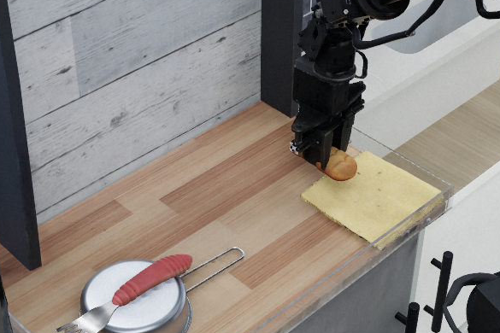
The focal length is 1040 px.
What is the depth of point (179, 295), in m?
0.886
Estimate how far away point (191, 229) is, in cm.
99.3
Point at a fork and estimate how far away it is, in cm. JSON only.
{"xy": [102, 313], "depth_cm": 86.4}
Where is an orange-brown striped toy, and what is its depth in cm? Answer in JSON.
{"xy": [343, 170], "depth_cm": 99.0}
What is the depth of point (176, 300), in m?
0.880
